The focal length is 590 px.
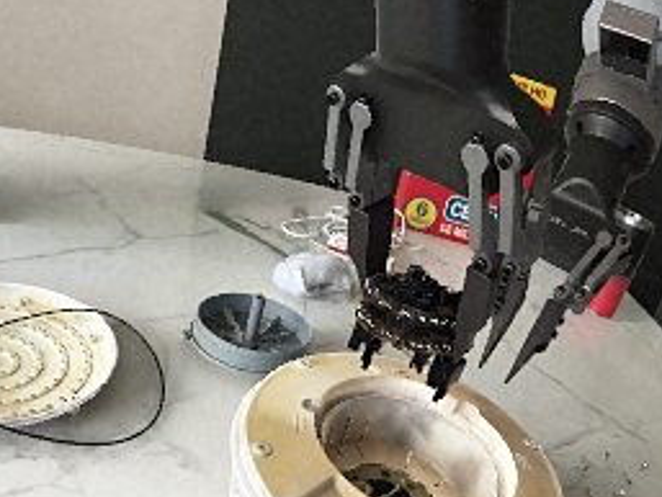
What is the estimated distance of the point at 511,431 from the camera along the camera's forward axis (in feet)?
1.113

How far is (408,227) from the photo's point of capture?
3.402 feet

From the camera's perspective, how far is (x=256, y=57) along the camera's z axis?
1.901 m

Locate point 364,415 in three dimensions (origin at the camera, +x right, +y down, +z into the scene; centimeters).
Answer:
(2.3, 9.8, 34.7)

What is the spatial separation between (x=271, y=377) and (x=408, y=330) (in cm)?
9.3

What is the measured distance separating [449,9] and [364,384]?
22.7 centimetres

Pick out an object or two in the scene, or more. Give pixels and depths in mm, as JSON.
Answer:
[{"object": "cream round perforated dish", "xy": [24, 361], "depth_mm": 412}, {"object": "black heating element", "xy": [385, 318], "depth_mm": 278}, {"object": "grey plastic round cap", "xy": [284, 333], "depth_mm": 554}]

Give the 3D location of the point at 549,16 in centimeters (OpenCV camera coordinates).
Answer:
(79.0, -77.8, 187.5)

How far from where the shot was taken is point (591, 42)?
1.446ft

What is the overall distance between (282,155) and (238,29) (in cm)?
45.0

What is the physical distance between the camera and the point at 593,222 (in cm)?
38.0

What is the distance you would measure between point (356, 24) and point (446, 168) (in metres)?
1.792

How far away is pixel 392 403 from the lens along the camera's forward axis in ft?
1.148

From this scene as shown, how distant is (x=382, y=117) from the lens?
235 mm

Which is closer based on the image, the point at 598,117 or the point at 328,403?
the point at 328,403

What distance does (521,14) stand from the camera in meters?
1.872

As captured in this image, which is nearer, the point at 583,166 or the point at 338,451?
the point at 338,451
